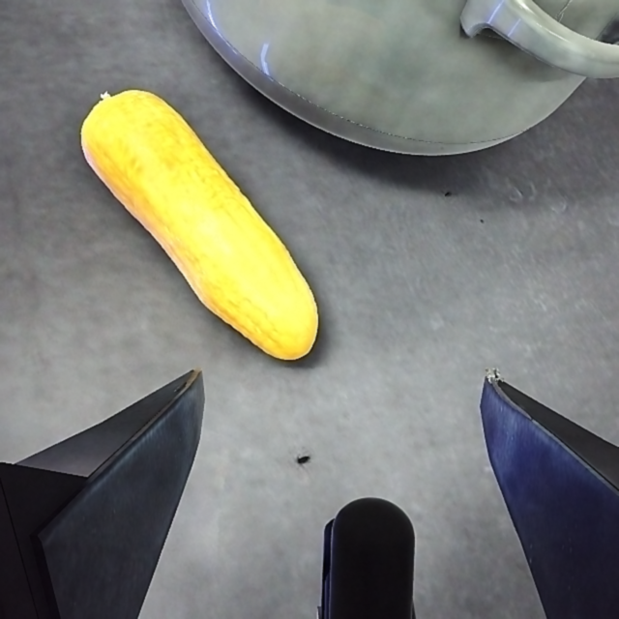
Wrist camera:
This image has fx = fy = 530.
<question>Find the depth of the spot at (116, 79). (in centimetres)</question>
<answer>25.2</answer>
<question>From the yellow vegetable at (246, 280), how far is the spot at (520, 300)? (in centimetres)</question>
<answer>15.7</answer>
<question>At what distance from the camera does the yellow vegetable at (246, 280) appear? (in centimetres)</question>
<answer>20.0</answer>
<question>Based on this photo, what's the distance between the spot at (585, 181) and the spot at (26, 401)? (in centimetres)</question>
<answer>32.3</answer>
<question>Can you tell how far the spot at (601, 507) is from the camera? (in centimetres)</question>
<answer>8.3</answer>
